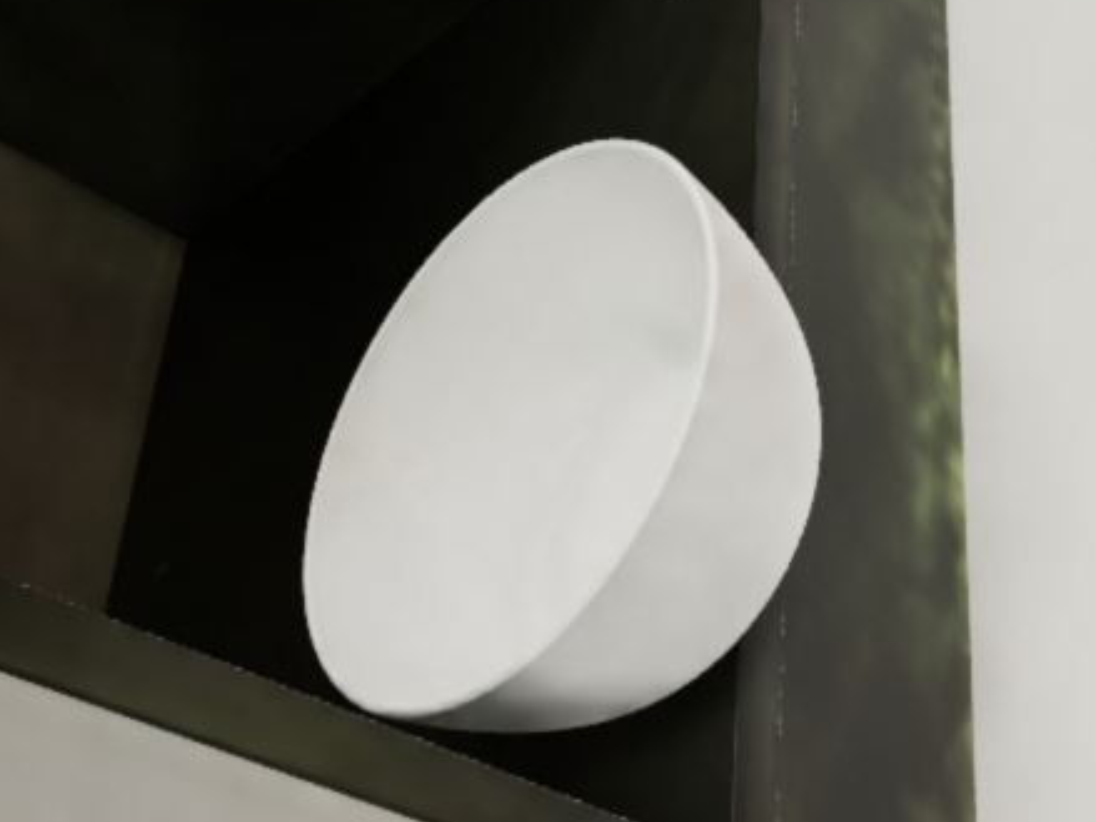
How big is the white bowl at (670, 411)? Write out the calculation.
Real size ≈ 10.2 cm
Edge pixels: (425, 724), (721, 206)
Apparent size = √((721 - 425)² + (724 - 206)²) = 597 px
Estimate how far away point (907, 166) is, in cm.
46.6
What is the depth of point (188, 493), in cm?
55.6
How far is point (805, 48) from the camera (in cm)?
45.0
